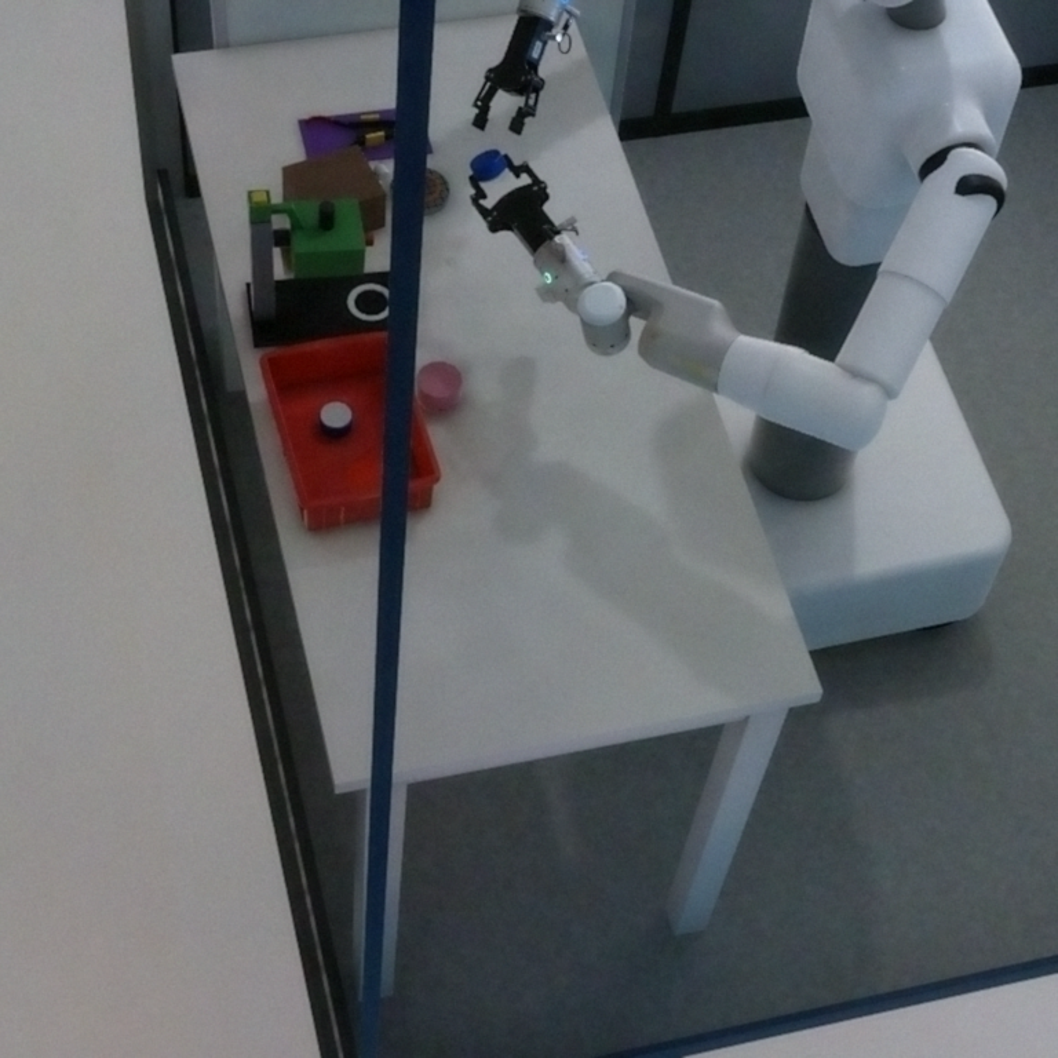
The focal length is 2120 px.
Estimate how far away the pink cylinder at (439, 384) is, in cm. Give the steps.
Actual size ~ 6.5 cm
Edges: (439, 360), (439, 410)
Size in the image = 410 - 360 = 50 px
Depth = focal length * actual size / size in the image = 2120 * 6.5 / 50 = 275.6 cm
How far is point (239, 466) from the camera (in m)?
3.571
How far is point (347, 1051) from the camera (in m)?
2.945
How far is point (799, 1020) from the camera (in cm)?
305.5
